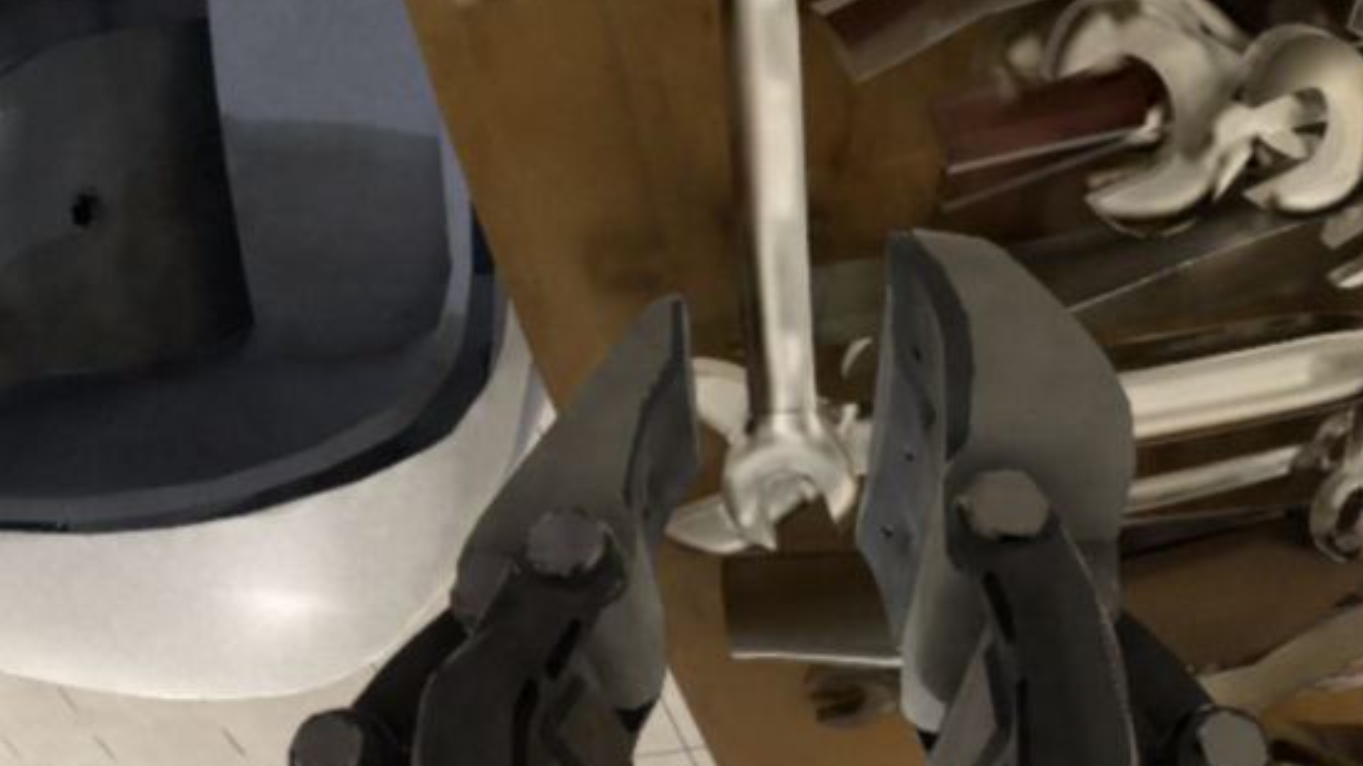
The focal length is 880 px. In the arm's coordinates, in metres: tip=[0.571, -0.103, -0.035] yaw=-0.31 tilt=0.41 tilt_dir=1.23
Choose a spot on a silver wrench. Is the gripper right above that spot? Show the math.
Silver wrench: pixel (752, 128)
Spot straight below the gripper: (778, 241)
Gap right in the picture: about -0.004 m
Gap up in the picture: about 0.022 m
Picture right, in the arm's axes = (cos(yaw), sin(yaw)) = (cos(-0.31), sin(-0.31)) = (0.952, -0.305)
Picture up, in the arm's axes = (-sin(yaw), cos(yaw)) = (0.305, 0.952)
Move = gap right * picture right + gap up * picture up = -0.004 * (0.952, -0.305) + 0.022 * (0.305, 0.952) = (0.003, 0.022) m
Target = tip + move = (0.571, -0.103) + (0.003, 0.022) = (0.574, -0.081) m
Distance to move = sqrt(0.003^2 + 0.022^2) = 0.022 m
Lined up (within 0.02 m)? 0.022 >= 0.02, so no
